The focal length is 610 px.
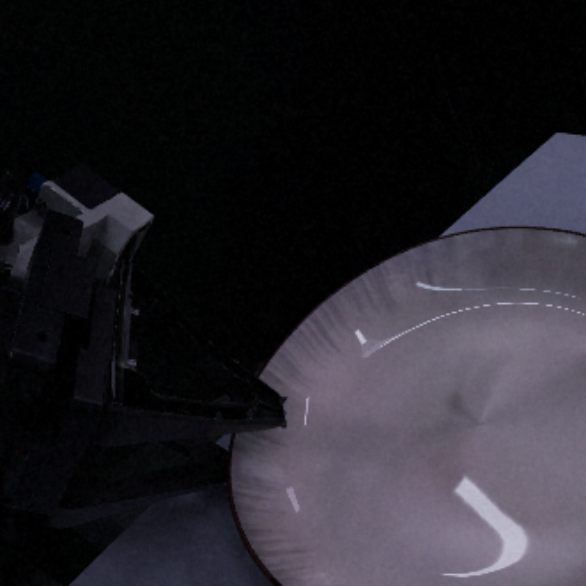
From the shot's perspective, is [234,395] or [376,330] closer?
[234,395]

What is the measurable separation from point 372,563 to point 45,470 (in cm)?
10.9

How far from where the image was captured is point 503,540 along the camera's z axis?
0.555 feet

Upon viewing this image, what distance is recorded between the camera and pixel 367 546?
0.191 metres

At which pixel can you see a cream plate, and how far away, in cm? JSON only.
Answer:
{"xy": [496, 370], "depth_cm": 22.5}

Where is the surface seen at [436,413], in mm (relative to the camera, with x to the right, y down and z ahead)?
(54, 46, 222)

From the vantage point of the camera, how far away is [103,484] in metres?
0.207

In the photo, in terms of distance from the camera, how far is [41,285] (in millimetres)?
161

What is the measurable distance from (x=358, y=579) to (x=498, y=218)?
0.218 metres

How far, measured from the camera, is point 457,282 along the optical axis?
0.265 meters

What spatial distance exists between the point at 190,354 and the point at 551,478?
13.1 centimetres

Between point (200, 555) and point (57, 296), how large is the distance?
126 mm

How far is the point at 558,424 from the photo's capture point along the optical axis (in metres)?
0.193

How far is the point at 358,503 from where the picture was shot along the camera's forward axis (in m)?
0.206

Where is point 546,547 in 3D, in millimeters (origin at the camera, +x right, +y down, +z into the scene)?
(75, 78, 161)

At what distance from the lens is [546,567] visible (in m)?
0.155
